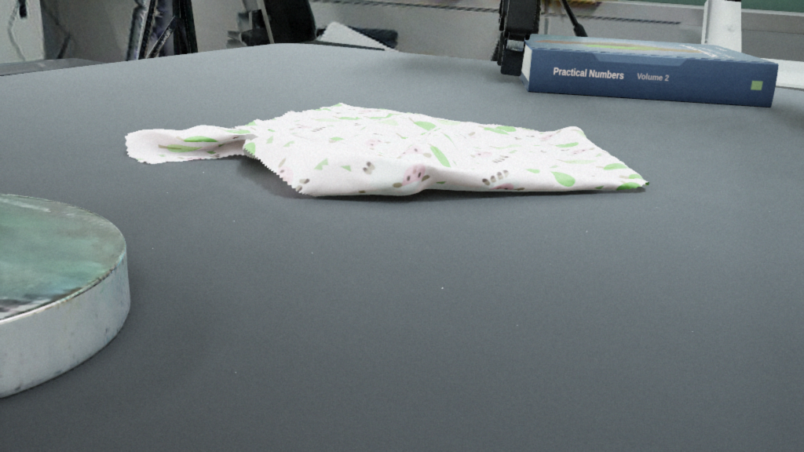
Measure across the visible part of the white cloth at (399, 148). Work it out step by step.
True span: about 29.5 cm
Edges: (127, 153), (595, 145)
Apparent span = sqrt((595 - 127)^2 + (153 - 145)^2) = 468 px
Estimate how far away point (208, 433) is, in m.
0.209
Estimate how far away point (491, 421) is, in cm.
22.2
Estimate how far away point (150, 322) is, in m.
0.270
